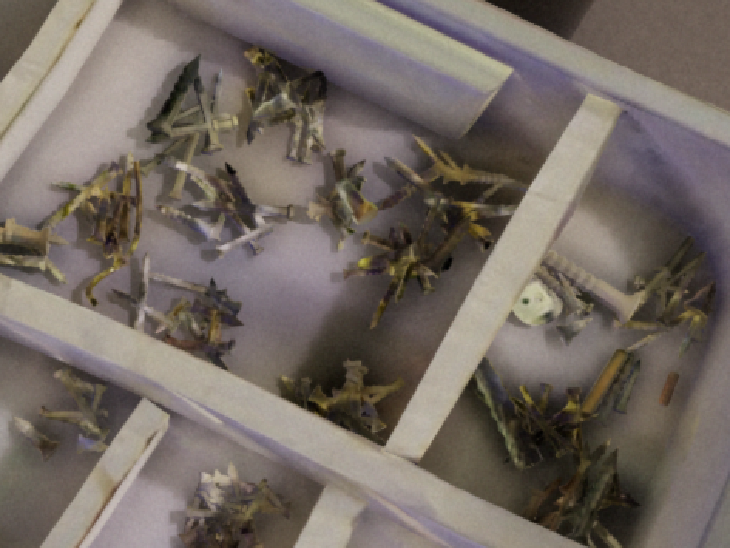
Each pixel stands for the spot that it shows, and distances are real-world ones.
Question: Please estimate how far the spot at pixel [65, 240] lies from the spot at pixel [244, 298].
Answer: 6.4 cm

Question: From where this photo was taken, how far away is the spot at pixel [253, 240]?
Answer: 87.0 cm

Question: Find the distance between the spot at pixel [721, 493] and the camera.
Answer: 81.6 cm

Question: Distance of the spot at pixel [244, 298] from the lens?
Answer: 87.1 cm

Question: Estimate the distance from the camera to the spot at pixel [622, 48].
Answer: 160.1 cm

Question: Could you tell me how far apart the spot at pixel [253, 240] and the spot at pixel [161, 504] really are?
Answer: 9.5 cm

Question: Length of the straight line joining the spot at pixel [622, 48] and the spot at pixel [365, 298]?
Answer: 76.0 cm

